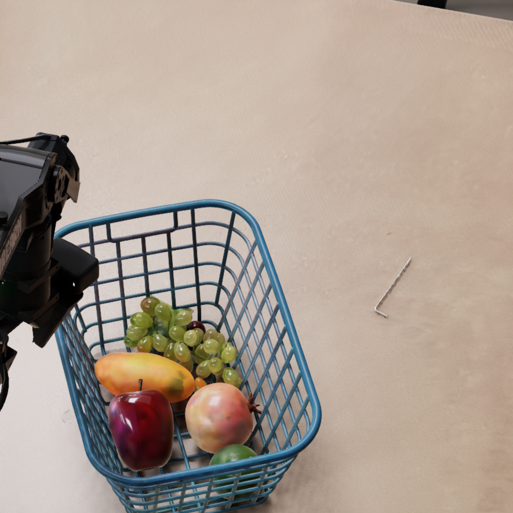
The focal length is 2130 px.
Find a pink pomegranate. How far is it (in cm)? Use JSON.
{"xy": [213, 416], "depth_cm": 227.6}
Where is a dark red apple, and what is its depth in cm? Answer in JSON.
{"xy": [145, 441], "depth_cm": 226.9}
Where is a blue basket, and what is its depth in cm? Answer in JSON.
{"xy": [82, 374], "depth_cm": 224.4}
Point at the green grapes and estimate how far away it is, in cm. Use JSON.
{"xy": [145, 332], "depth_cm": 236.9}
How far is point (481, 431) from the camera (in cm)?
237.1
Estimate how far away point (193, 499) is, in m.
2.30
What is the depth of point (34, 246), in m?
2.01
